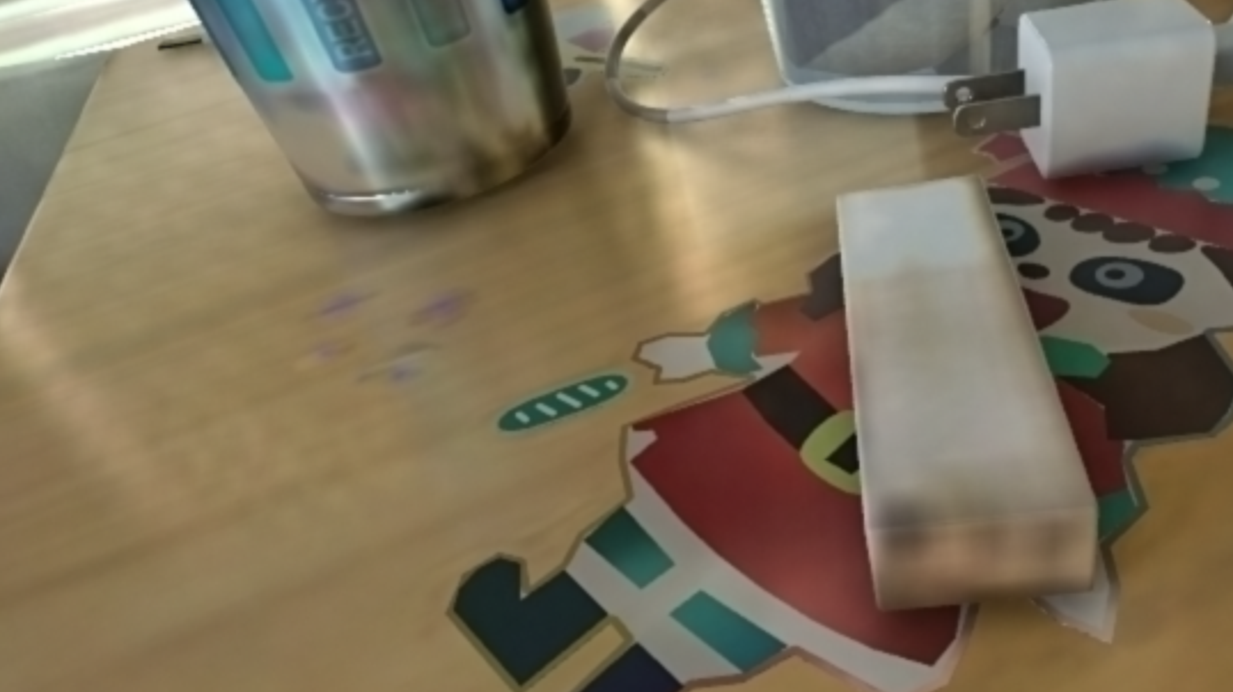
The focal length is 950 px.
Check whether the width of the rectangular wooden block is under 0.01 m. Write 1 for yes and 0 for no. 0
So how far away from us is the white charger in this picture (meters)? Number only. 0.170
